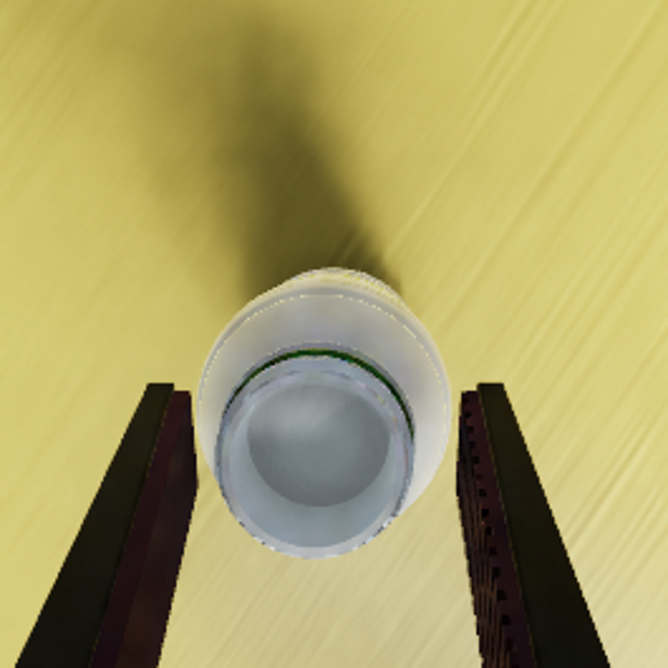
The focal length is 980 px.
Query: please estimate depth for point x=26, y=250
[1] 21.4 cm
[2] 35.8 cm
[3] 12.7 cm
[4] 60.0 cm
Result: 2
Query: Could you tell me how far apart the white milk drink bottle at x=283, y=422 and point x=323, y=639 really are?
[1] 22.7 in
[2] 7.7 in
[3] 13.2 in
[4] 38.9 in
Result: 2
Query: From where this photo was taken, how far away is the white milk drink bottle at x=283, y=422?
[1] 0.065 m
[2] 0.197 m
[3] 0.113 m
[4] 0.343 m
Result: 2
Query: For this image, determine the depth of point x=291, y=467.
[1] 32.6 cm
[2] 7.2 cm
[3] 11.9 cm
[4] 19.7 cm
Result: 4
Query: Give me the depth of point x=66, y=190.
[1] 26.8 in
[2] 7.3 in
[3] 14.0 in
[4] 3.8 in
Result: 3
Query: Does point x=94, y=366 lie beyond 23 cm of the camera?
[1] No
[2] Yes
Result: 2
